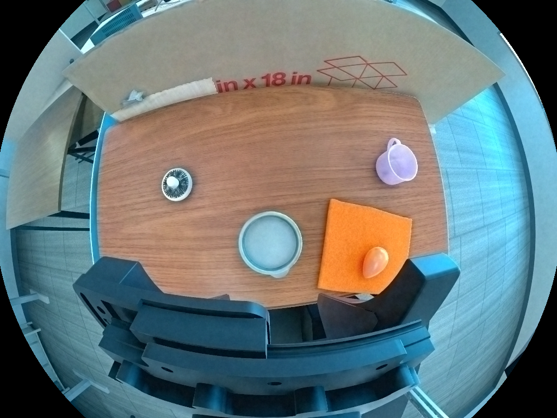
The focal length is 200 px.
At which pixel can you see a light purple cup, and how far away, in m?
[397,160], 0.260 m

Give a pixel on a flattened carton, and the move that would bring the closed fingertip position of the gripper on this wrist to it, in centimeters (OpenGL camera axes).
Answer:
[192,30], offset (-9.4, 27.5, 0.8)

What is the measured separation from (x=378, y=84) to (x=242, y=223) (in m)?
0.328

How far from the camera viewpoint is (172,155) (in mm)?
259

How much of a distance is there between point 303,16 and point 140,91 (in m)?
0.256

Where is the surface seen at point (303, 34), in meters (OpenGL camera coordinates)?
(0.030, 0.213, -0.170)

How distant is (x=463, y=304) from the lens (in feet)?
3.070

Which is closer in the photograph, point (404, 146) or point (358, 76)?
point (404, 146)

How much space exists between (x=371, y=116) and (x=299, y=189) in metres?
0.178

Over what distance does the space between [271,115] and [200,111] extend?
11.3 centimetres

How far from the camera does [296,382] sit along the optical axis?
2.4cm

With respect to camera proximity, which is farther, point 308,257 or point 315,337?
point 315,337

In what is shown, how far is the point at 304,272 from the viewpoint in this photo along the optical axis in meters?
0.250

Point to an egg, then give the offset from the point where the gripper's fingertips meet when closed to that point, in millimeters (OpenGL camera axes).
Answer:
(370, 263), offset (120, 5, -73)

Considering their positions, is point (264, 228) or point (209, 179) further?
point (209, 179)

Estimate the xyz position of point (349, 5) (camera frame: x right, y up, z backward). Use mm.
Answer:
(77, 222, -120)

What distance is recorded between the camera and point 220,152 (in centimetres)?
26.1

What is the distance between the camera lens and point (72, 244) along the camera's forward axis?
890mm

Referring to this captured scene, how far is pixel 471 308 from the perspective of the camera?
3.063 feet

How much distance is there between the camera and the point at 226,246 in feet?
0.820
